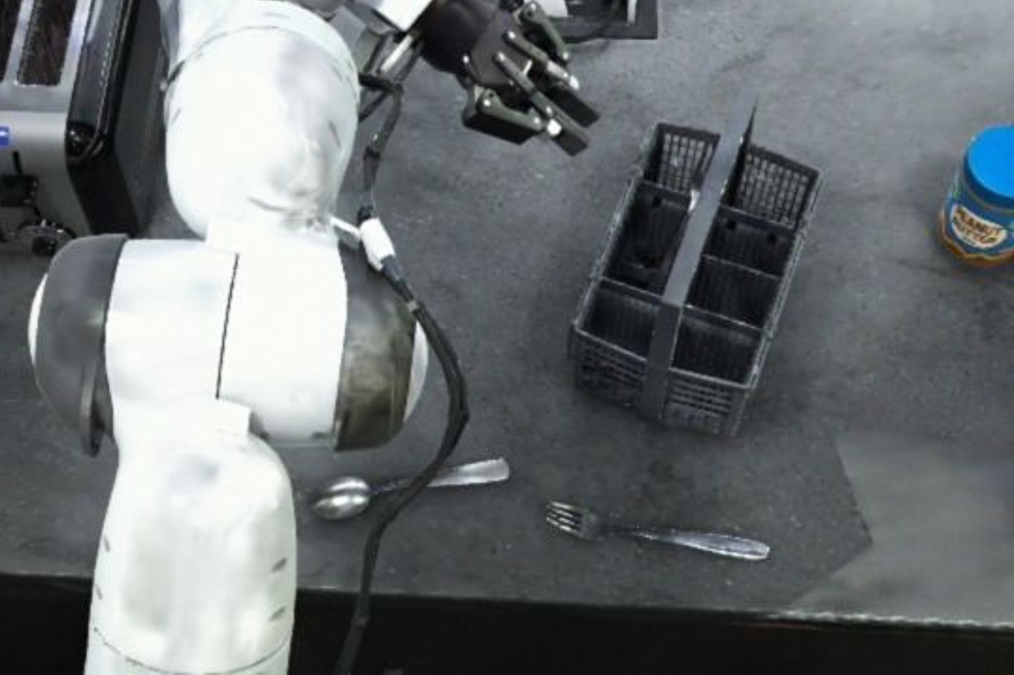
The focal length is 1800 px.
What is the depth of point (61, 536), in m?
1.505
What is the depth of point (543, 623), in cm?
243.1
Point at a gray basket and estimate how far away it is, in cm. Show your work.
Position in the image: (717, 263)
Opposite edges: (642, 418), (753, 90)
Span in the image = √((753 - 642)² + (418 - 90)²) = 346 px
Actual span ≈ 28.9 cm
Depth = focal length · actual span / span in the image = 1800 · 28.9 / 346 = 150.3 cm
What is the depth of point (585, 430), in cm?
153.3
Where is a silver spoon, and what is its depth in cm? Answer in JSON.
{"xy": [330, 502], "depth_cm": 149.7}
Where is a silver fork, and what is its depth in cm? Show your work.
Position in the image: (592, 530)
Opposite edges: (556, 517), (763, 558)
Span in the image = √((763 - 556)² + (558 - 517)²) = 211 px
Actual span ≈ 17.1 cm
Depth = focal length · actual span / span in the image = 1800 · 17.1 / 211 = 145.9 cm
